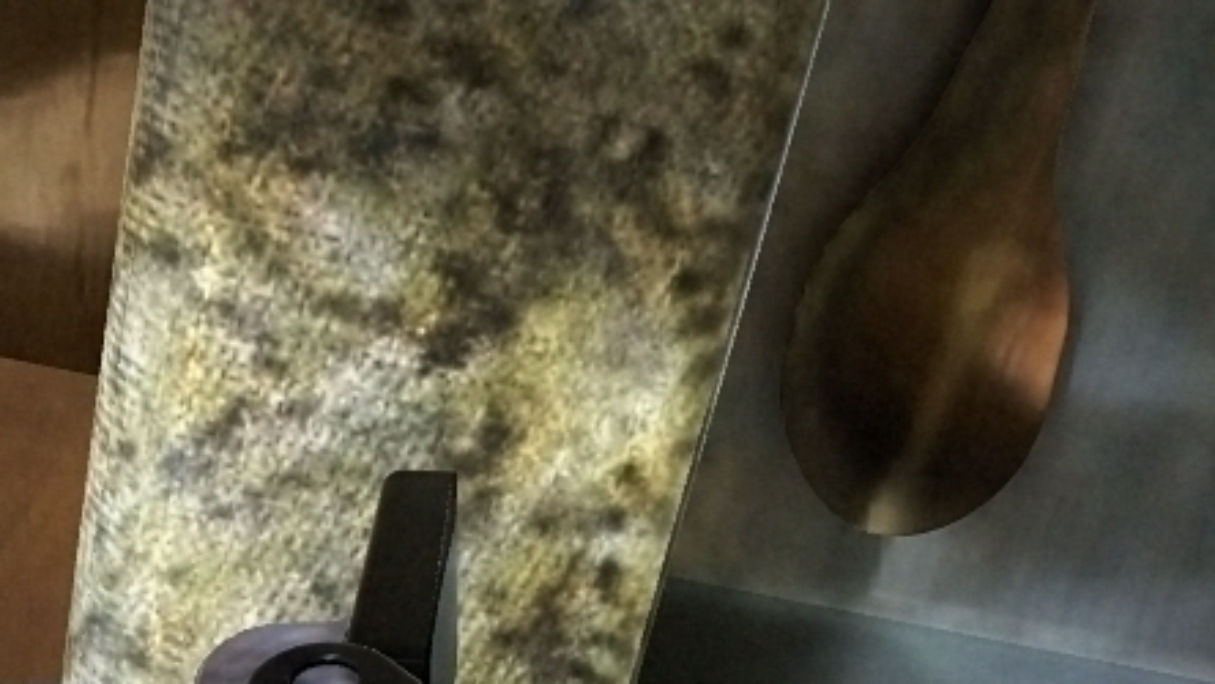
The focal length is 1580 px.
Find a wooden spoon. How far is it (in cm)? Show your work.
Pixel: (915, 329)
Opposite edges: (837, 230), (1069, 288)
Size in the image = sqrt((1069 - 837)^2 + (288 - 230)^2) = 239 px
Physical size: about 5.9 cm
Depth = focal length * physical size / size in the image = 1580 * 5.9 / 239 = 39.0 cm
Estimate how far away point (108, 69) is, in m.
1.058
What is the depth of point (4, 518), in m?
0.838
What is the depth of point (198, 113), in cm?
22.6
